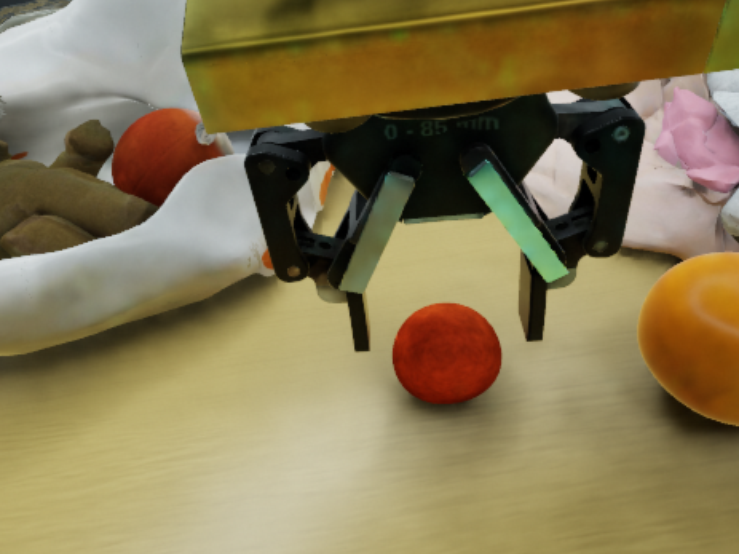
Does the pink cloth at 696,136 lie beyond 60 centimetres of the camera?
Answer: no
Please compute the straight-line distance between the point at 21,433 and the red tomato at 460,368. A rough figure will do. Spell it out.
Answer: twenty-two centimetres
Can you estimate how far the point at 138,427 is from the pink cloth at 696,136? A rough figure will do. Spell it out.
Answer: thirty-five centimetres
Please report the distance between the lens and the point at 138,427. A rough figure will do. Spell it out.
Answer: thirty-two centimetres
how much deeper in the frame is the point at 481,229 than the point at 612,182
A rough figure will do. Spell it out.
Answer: nineteen centimetres
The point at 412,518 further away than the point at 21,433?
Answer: no
